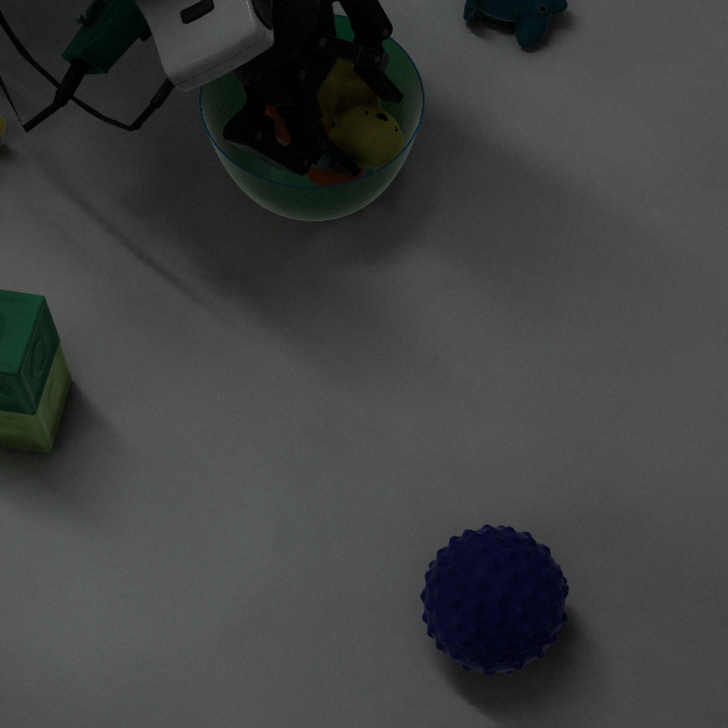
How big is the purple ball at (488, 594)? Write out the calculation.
True size ≈ 8.4 cm
Opposite edges: (436, 552), (552, 645)
Apparent size = √((552 - 436)² + (645 - 552)²) = 149 px
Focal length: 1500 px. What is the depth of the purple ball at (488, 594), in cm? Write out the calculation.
Distance from the camera = focal length × true size / apparent size = 1500 × 8.4 / 149 = 84.6 cm
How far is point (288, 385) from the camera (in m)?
0.986
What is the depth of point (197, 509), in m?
0.933
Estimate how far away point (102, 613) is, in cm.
89.1
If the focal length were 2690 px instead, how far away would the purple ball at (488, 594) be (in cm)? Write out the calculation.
Distance from the camera = focal length × true size / apparent size = 2690 × 8.4 / 149 = 151.7 cm
